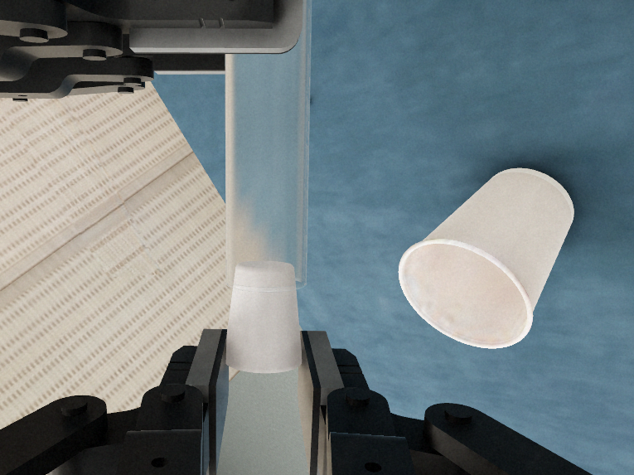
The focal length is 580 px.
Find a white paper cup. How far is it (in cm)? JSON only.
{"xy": [455, 274], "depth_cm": 35.5}
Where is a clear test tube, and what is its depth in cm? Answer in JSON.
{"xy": [266, 94], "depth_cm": 13.3}
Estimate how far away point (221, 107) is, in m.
0.487
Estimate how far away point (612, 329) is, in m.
0.368
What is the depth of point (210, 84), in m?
0.478
